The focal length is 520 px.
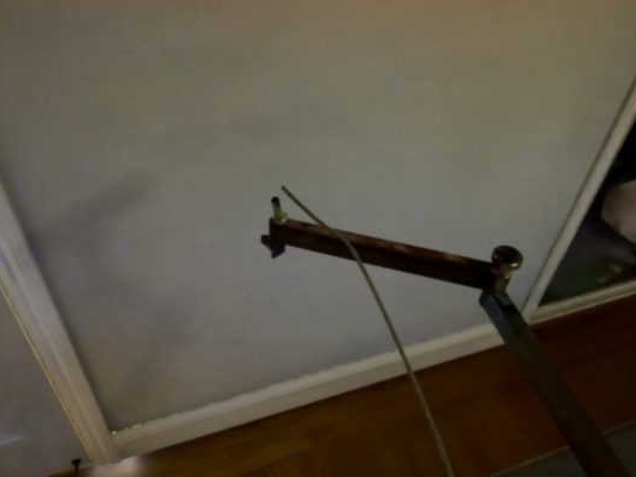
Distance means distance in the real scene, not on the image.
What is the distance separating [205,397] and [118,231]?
63.4 centimetres

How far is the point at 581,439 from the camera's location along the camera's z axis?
0.42 metres

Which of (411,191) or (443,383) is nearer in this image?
(411,191)

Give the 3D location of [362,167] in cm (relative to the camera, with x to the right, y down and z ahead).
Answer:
(9.0, -14.5, 106.1)

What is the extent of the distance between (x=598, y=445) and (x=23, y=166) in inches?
32.80

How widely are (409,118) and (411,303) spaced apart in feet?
2.00

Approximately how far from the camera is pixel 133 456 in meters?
1.44

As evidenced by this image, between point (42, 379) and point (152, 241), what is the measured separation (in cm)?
44.0

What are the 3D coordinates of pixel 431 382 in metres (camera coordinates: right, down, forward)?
(0.364, 0.462, 1.673)

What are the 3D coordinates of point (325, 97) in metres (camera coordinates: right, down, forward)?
(0.013, -0.251, 0.921)

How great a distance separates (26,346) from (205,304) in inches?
14.45

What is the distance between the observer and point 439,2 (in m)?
0.88

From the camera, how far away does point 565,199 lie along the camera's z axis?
140.0 cm

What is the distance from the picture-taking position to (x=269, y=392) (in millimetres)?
1477

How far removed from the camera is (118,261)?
0.99m

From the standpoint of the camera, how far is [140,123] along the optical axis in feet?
2.71

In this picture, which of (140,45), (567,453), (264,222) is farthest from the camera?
(567,453)

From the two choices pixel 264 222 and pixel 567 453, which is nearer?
pixel 264 222

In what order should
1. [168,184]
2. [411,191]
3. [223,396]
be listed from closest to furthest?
1. [168,184]
2. [411,191]
3. [223,396]

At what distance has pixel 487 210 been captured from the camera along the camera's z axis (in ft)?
4.29

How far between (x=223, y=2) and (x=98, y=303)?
2.081 feet

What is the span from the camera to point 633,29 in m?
1.08

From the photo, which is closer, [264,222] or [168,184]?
[168,184]
